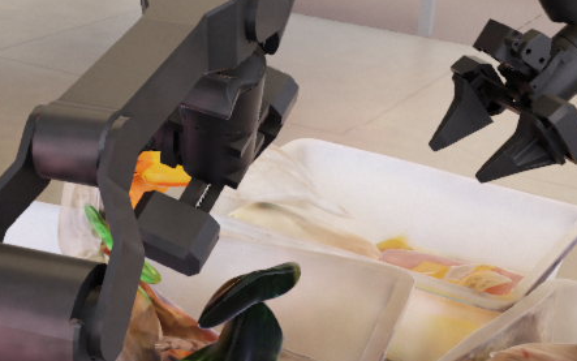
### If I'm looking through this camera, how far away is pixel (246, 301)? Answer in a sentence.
The camera is separated from pixel (246, 301) by 93.2 cm.

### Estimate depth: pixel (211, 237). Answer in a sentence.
The image puts pixel (211, 237) at a depth of 83.1 cm.

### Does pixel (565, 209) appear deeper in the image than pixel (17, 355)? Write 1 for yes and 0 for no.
1

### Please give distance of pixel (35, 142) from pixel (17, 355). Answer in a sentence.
A string stretched from pixel (35, 142) to pixel (17, 355) would measure 10.4 cm.

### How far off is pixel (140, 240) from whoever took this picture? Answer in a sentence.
Pixel (140, 240) lies at roughly 58.3 cm from the camera.

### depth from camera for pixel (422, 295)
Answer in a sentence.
The camera is separated from pixel (422, 295) by 123.0 cm.

